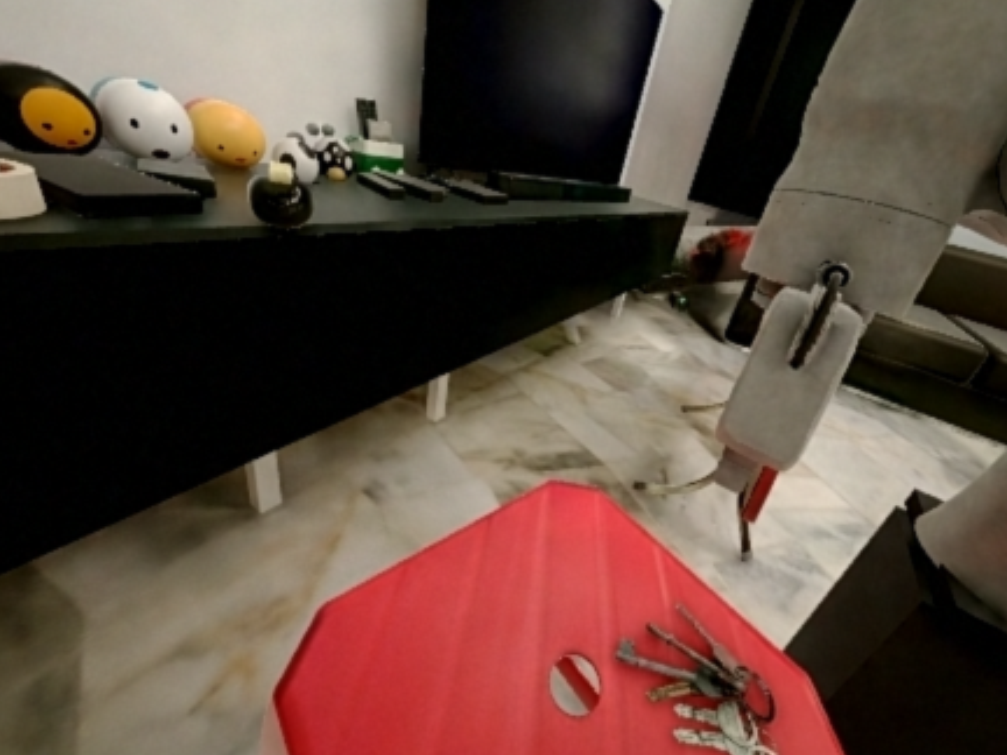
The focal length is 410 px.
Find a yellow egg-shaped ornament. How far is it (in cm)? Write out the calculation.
Position in the image: (234, 126)
Edge pixels: (212, 160), (238, 107)
Size in pixels = √((238 - 212)² + (160 - 107)²) = 59 px
True size ≈ 10.0 cm
Distance from the camera = focal length · true size / size in pixels = 410 · 10.0 / 59 = 69.5 cm
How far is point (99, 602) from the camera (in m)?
0.601
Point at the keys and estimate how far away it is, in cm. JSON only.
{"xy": [688, 683], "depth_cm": 26.2}
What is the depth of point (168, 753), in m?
0.486
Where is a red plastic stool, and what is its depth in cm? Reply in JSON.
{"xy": [462, 611], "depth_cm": 27.6}
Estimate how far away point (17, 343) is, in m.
0.367
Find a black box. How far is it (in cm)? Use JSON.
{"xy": [94, 199], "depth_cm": 39.7}
